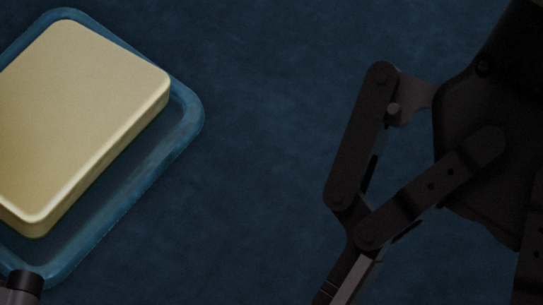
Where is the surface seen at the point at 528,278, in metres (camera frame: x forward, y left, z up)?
(0.577, -0.093, -0.046)

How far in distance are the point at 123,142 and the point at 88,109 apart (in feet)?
0.082

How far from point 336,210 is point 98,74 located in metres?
0.254

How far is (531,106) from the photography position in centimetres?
58.6

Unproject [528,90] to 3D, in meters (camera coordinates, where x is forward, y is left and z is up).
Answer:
(0.584, -0.094, 0.023)

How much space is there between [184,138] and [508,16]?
293mm

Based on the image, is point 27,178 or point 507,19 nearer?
point 507,19

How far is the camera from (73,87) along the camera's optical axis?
0.813 metres

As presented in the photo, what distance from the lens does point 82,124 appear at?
31.68 inches

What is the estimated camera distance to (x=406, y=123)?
1.989ft

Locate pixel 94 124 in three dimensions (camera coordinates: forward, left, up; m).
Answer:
(0.805, 0.089, 0.014)

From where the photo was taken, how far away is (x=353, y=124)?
1.969 ft

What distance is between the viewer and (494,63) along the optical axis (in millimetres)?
593

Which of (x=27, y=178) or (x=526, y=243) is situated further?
(x=27, y=178)

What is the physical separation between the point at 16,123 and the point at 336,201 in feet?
0.839

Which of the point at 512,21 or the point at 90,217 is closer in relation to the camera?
the point at 512,21

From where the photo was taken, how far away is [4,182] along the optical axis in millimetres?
787

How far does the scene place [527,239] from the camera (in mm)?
577

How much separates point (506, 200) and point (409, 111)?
5.1 centimetres

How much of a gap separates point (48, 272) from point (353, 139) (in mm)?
254

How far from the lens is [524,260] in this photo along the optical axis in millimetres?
577
